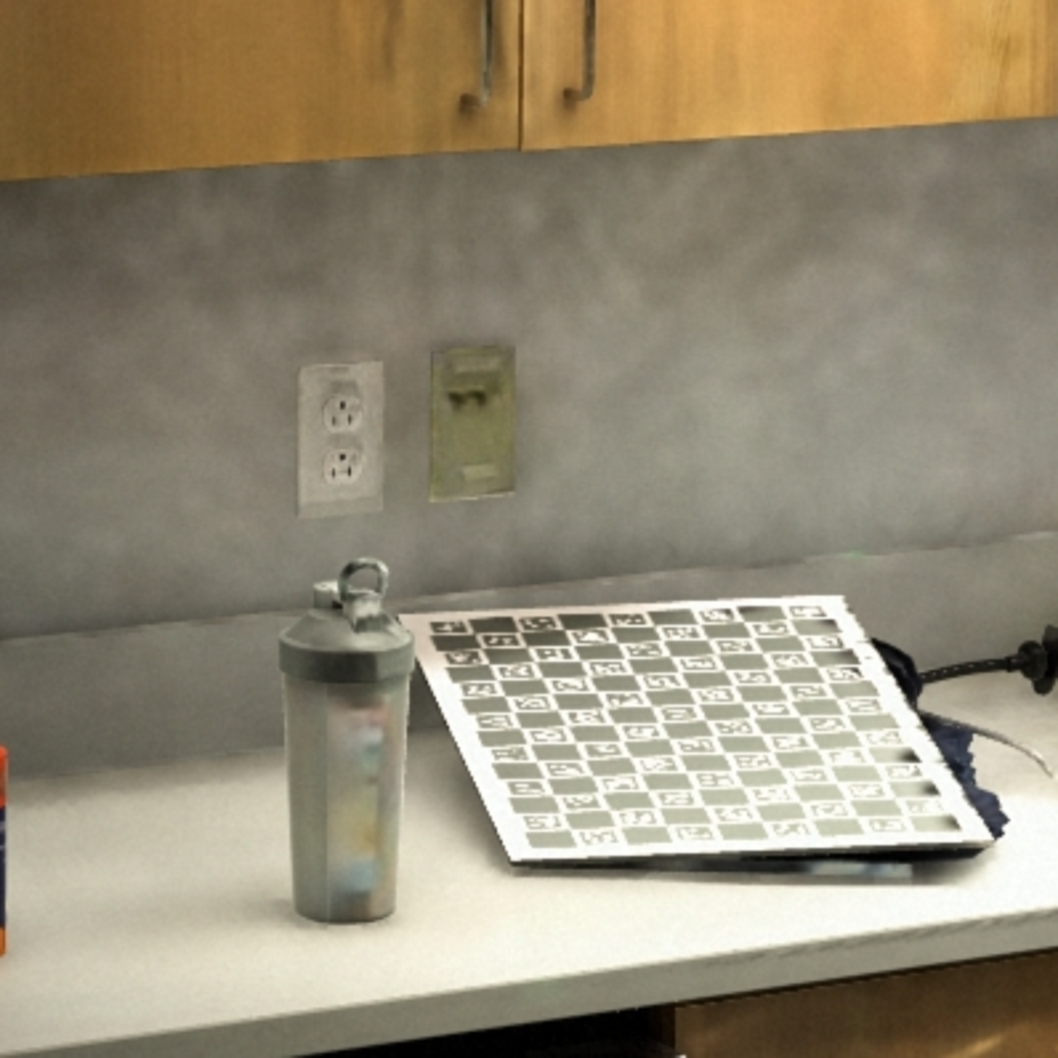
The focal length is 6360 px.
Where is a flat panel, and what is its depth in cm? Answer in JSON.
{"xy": [772, 732], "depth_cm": 449.4}
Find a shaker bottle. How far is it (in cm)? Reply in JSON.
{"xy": [333, 716], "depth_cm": 417.2}
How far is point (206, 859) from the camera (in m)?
4.362
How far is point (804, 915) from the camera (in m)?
4.263
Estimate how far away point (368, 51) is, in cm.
422.4
